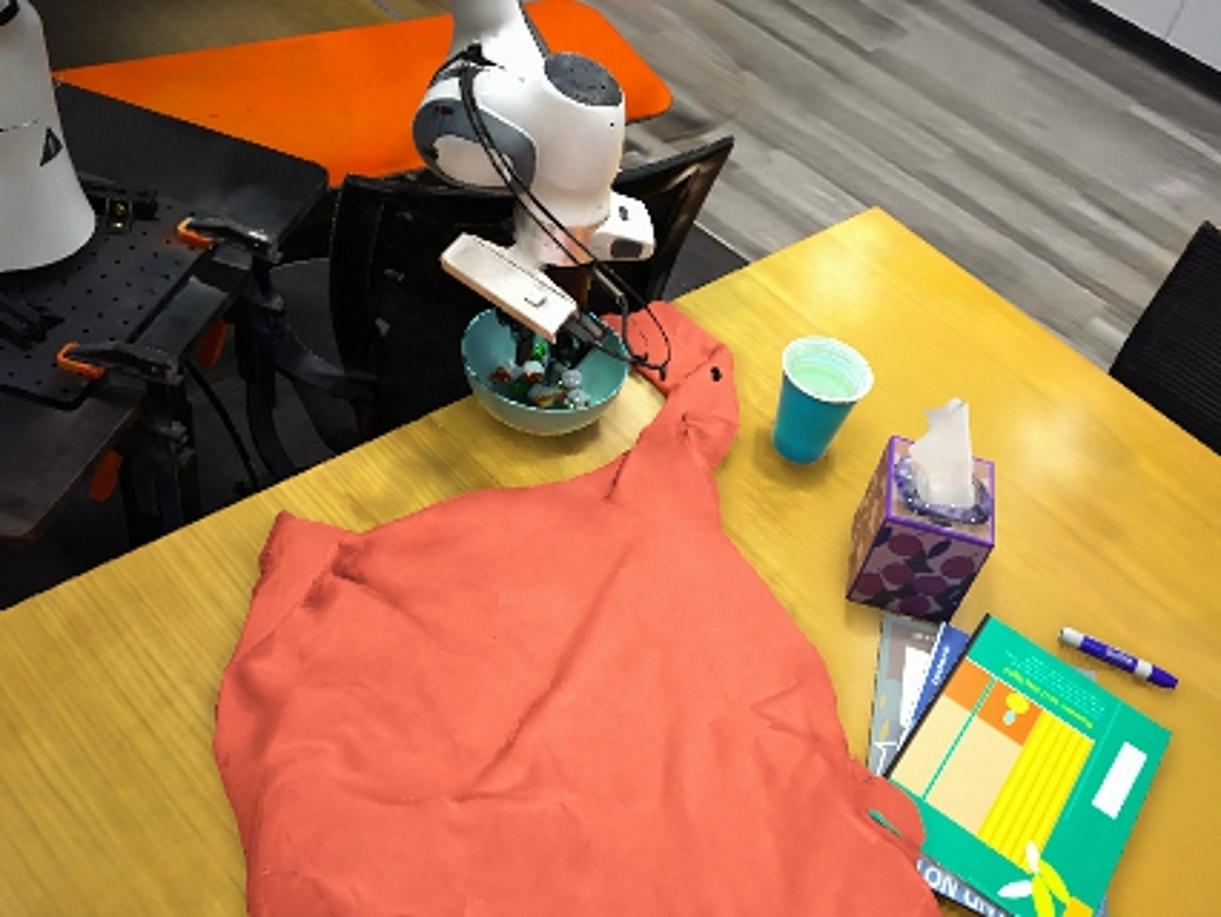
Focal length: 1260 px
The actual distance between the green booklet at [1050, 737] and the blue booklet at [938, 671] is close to 0.117 m.
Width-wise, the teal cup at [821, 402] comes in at 0.078 m.
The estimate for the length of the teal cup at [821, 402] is 0.136 m.
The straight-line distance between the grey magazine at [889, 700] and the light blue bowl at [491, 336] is 0.563 m.
